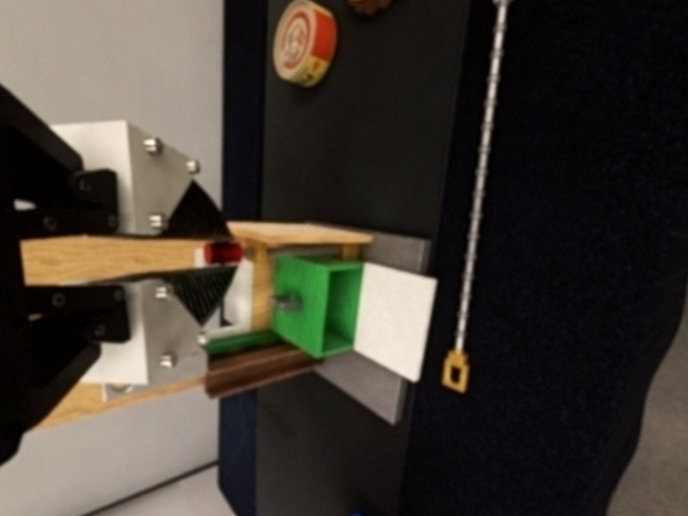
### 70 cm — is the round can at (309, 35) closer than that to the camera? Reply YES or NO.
YES

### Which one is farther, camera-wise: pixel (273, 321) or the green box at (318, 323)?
pixel (273, 321)

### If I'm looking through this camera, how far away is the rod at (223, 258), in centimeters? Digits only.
24.4

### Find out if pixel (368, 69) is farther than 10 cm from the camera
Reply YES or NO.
YES

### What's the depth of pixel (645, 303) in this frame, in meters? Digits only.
0.213

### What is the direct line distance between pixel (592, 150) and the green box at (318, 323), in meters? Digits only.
0.230

